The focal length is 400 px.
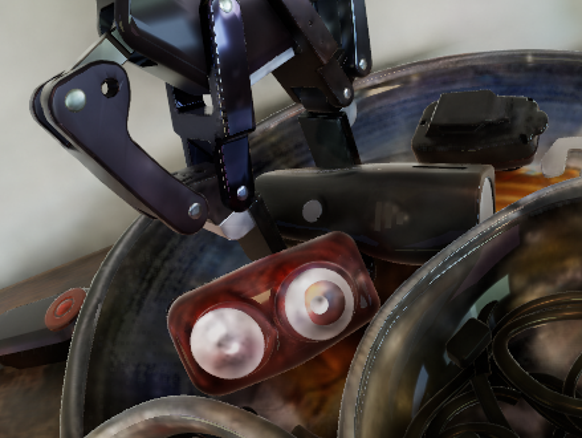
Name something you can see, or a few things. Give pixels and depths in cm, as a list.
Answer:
- white hook (581,145): 14.6 cm

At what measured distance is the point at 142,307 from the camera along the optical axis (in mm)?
152

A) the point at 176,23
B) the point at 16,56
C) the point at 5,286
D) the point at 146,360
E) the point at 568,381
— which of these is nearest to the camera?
the point at 568,381

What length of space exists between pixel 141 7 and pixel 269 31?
47 mm

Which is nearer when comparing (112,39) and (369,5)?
(112,39)

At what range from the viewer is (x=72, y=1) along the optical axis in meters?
0.183

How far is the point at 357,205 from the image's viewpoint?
0.414 feet

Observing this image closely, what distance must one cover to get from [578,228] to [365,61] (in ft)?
0.359

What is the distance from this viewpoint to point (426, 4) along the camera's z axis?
209 millimetres

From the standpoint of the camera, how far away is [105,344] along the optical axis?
13.1 centimetres

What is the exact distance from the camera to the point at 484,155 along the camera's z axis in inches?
6.02

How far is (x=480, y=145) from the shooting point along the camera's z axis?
0.498ft

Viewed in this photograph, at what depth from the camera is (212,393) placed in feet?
0.362

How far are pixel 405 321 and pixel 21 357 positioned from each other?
7.88 inches

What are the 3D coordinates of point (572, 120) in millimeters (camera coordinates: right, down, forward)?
(142, -47, 160)

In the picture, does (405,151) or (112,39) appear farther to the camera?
(405,151)

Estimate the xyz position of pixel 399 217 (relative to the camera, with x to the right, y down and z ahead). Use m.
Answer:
(0.032, 0.000, 0.113)

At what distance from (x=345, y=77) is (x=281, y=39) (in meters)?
0.035
